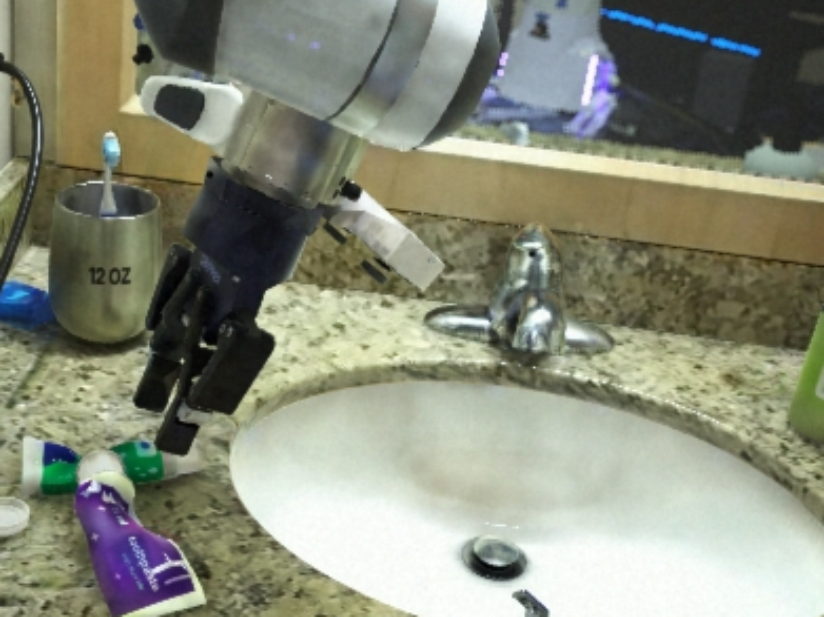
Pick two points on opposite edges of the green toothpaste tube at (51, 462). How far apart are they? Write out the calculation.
Real size ≈ 3.3 cm
Endpoints: (50, 494), (52, 444)
Size in the image = √((52 − 50)² + (494 − 444)²) = 50 px
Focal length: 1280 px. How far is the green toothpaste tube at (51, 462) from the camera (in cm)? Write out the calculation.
Distance from the camera = focal length × real size / size in the image = 1280 × 3.3 / 50 = 84.5 cm
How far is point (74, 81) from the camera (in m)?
1.074
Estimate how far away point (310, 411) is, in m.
1.021
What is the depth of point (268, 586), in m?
0.752
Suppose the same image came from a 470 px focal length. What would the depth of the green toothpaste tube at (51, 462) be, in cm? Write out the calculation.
Distance from the camera = focal length × real size / size in the image = 470 × 3.3 / 50 = 31.0 cm
